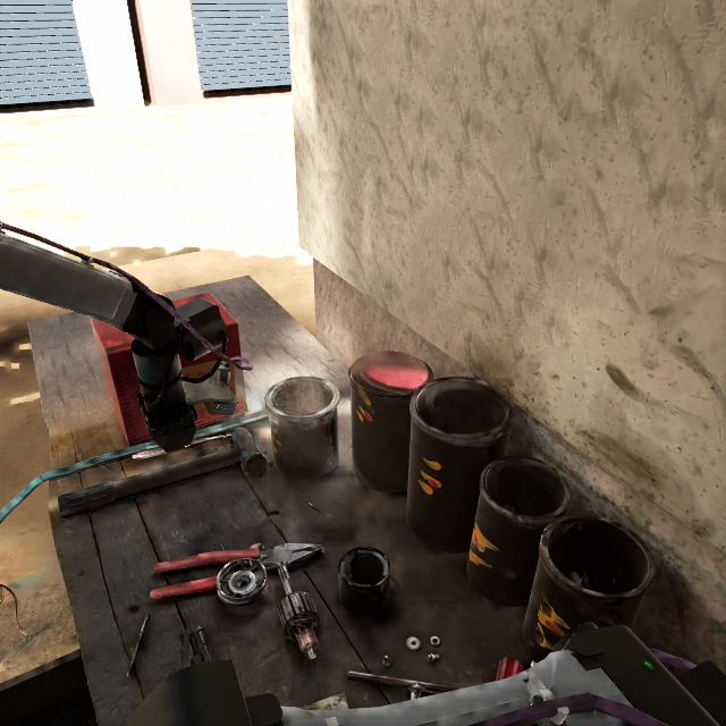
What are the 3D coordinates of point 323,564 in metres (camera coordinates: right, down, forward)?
(-0.048, 0.248, 0.749)

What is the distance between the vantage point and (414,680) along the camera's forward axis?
24.54 inches

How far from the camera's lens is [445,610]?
0.693 meters

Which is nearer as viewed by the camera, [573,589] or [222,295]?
[573,589]

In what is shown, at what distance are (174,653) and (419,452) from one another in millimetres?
344

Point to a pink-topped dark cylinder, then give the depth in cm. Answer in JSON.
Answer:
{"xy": [396, 370], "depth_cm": 80.8}

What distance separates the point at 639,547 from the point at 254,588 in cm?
41.3

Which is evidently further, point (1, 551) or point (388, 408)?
point (1, 551)

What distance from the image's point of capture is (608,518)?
630 mm

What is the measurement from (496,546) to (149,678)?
1.271 feet

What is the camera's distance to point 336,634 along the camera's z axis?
2.189 feet

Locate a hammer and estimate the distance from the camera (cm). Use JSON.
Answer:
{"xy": [260, 463], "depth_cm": 87.3}

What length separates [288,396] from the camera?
90.4cm

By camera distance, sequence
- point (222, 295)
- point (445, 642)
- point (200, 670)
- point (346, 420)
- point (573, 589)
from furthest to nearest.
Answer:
point (222, 295)
point (346, 420)
point (445, 642)
point (573, 589)
point (200, 670)

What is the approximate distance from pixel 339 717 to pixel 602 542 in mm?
495

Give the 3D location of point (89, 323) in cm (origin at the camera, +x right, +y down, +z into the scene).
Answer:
(-58.1, -8.3, 129.0)

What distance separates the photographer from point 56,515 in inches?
32.20

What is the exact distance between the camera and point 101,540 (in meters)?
0.781

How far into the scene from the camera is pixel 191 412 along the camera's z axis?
0.847 metres
